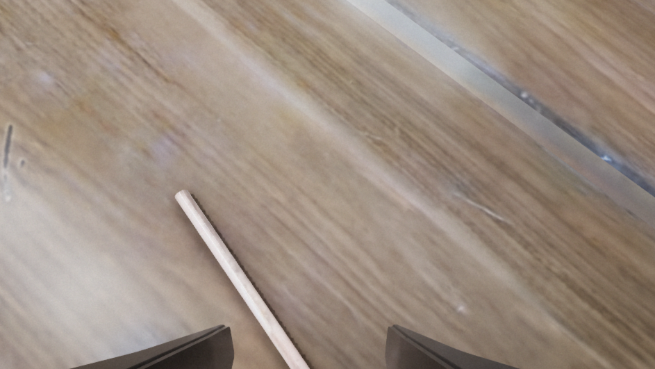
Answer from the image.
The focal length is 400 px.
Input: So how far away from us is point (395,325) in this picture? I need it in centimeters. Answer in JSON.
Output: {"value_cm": 10.0}
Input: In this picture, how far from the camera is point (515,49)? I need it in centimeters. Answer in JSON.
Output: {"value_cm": 23.7}
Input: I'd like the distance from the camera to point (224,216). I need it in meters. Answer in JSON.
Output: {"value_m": 0.184}
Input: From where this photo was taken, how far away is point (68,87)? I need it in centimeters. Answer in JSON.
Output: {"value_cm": 19.7}
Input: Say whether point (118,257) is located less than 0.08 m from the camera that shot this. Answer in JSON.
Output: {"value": false}
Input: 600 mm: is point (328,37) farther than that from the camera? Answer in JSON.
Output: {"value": false}
